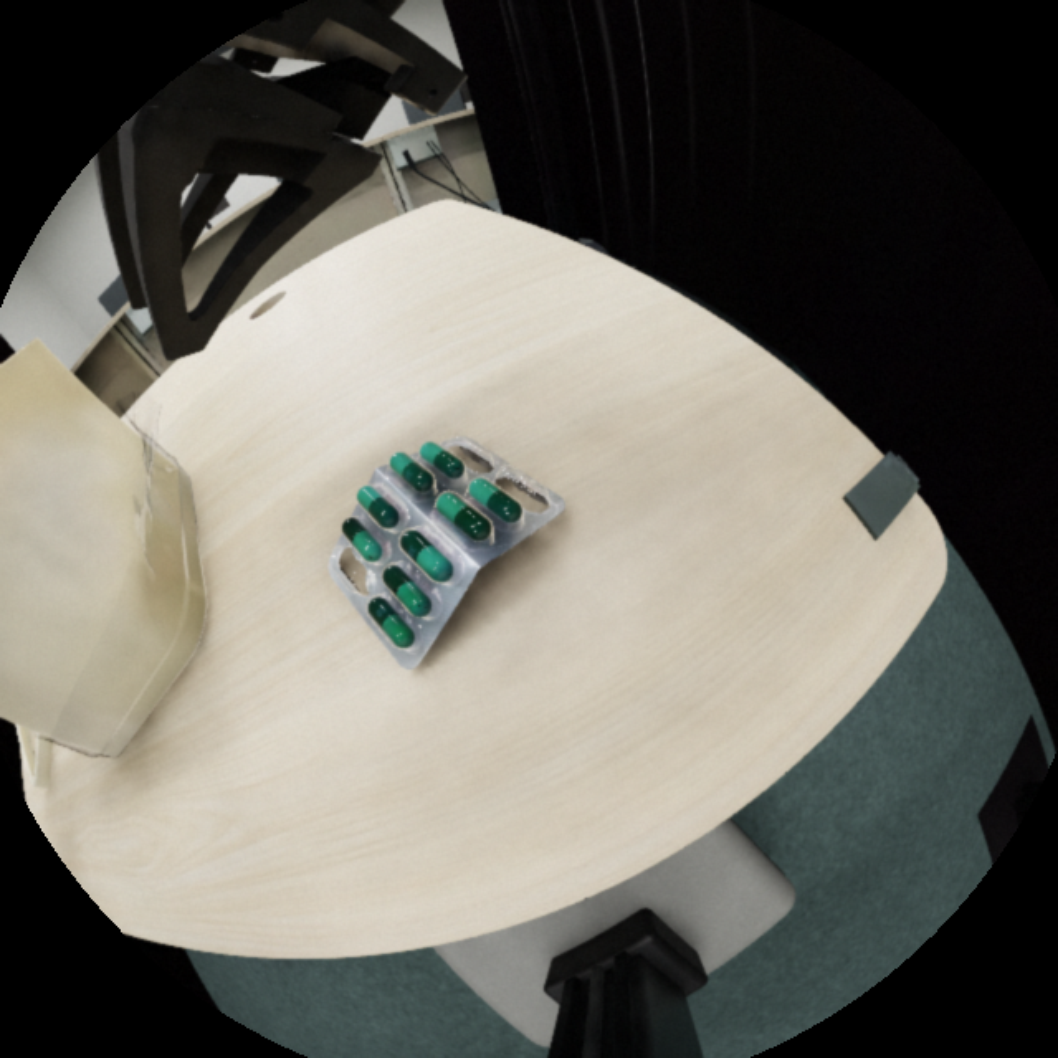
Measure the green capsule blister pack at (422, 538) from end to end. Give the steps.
Real span ≈ 7.4 cm
Edge pixels: (357, 609), (499, 457)
Apparent span = √((499 − 357)² + (609 − 457)²) = 208 px
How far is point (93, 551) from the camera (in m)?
0.08
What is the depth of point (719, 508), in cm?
12.1
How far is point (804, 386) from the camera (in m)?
0.14
